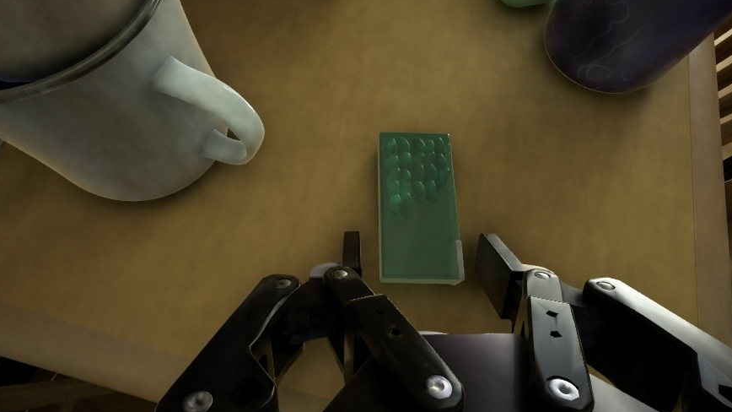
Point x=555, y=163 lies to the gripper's right.
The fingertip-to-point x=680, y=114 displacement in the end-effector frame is 15.8 cm to the right, 5.5 cm up and 5.9 cm forward.
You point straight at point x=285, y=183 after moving 6.6 cm to the left and 2.3 cm up.
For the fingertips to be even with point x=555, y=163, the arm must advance 3.7 cm.
